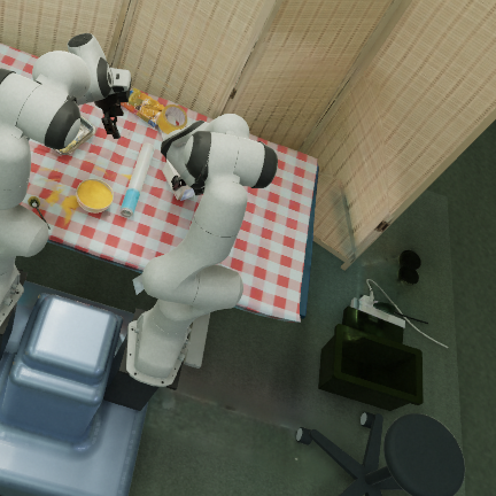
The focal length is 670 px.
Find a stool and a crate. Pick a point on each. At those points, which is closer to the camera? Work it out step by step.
Stool: at (426, 457), depth ≈ 228.1 cm
Crate: at (345, 358), depth ≈ 296.8 cm
Depths: 228.1 < 296.8
Closer to the camera: stool
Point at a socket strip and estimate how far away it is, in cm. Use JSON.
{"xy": [371, 304], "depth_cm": 310.0}
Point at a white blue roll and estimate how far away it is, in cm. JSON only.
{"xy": [126, 204], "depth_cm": 209.4}
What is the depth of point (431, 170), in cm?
261.2
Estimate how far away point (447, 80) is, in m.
2.339
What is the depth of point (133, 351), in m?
1.878
